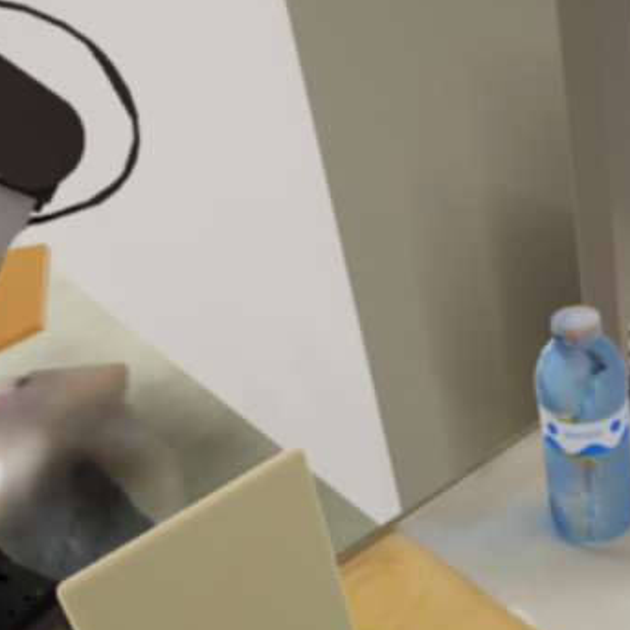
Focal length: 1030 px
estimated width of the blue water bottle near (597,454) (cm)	5
